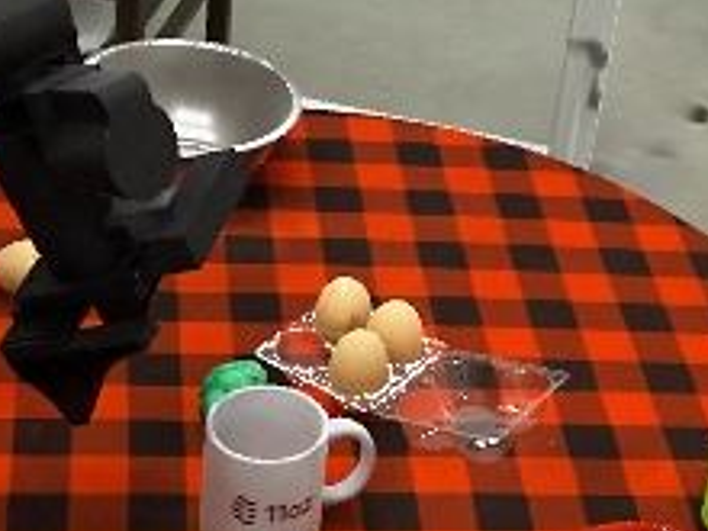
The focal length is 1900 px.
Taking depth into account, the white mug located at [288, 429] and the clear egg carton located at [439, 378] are 0.17 m apart.
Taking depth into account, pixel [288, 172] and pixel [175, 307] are 0.23 m apart.
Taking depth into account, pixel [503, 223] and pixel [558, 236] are 0.05 m apart.
